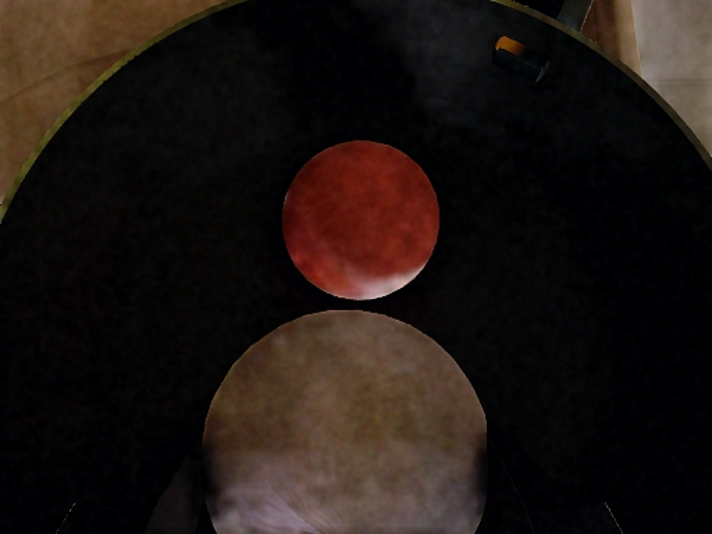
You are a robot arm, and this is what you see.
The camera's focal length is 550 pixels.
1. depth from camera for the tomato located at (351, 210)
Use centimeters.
Looks like 14.8 centimeters.
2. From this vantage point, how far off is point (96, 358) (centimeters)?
Around 17.5 centimeters.
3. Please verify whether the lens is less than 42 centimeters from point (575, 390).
yes
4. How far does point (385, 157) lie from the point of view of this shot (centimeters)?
Somewhere near 15.5 centimeters.
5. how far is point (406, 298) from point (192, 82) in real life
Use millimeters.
My estimate is 102 millimeters.
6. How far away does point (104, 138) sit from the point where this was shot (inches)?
6.8 inches, roughly.
